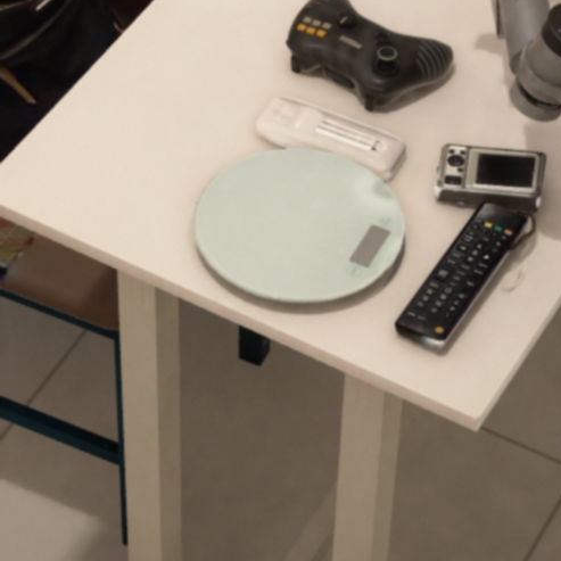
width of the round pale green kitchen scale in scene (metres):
0.19
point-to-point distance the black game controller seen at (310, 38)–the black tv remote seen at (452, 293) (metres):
0.33
